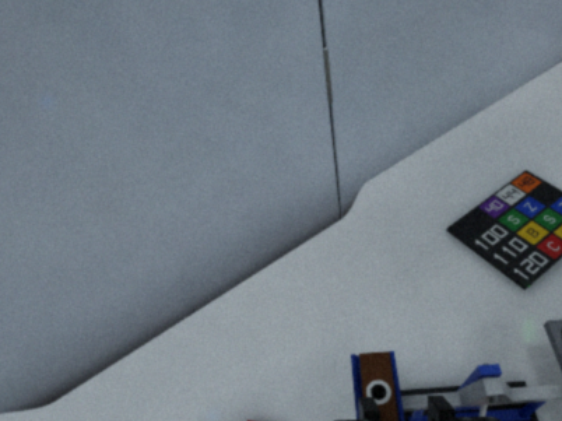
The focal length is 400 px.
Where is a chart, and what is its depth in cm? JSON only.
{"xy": [550, 220], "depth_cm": 38.7}
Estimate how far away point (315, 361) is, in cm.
33.3
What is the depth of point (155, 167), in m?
0.29
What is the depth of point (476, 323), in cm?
33.8
